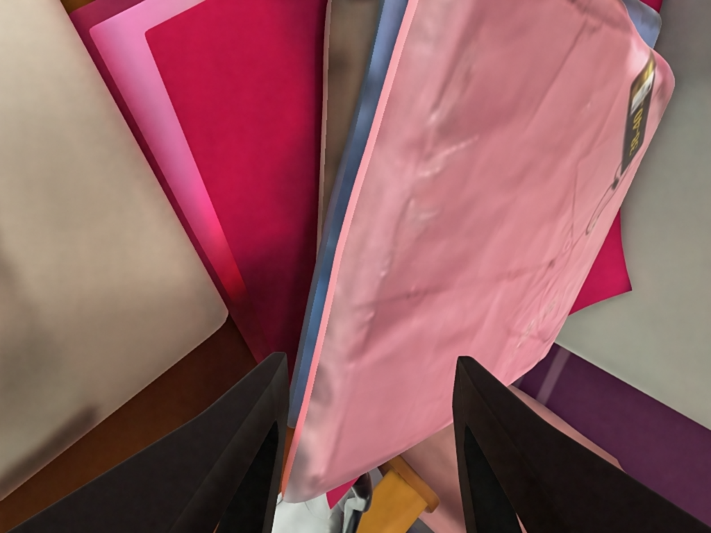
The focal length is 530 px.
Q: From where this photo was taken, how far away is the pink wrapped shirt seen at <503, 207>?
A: The depth at the pink wrapped shirt seen at <503, 207> is 10.1 in.
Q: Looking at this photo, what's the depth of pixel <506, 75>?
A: Judging by eye, pixel <506, 75> is 8.2 in from the camera.
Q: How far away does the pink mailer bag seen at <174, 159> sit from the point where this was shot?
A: The camera sees the pink mailer bag seen at <174, 159> at a depth of 7.5 in.
